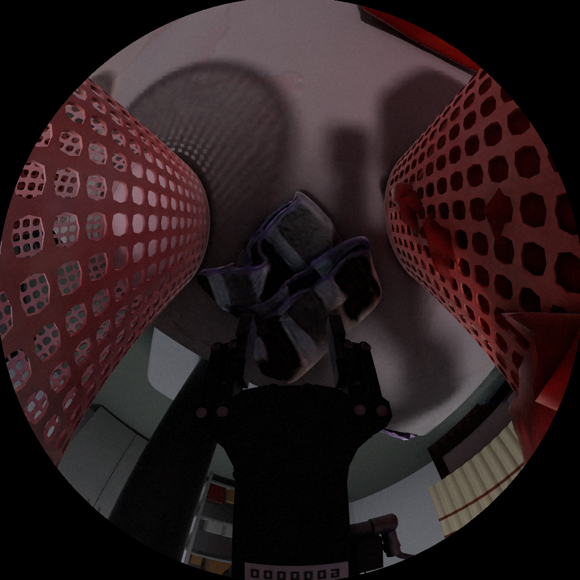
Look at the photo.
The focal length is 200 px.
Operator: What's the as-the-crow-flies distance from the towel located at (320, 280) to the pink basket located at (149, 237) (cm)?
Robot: approximately 14 centimetres
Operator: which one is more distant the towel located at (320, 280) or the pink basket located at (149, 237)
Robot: the towel
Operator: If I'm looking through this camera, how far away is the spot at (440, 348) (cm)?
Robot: approximately 26 centimetres
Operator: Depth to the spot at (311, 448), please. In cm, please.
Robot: approximately 6 centimetres
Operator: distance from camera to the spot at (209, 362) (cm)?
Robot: approximately 10 centimetres
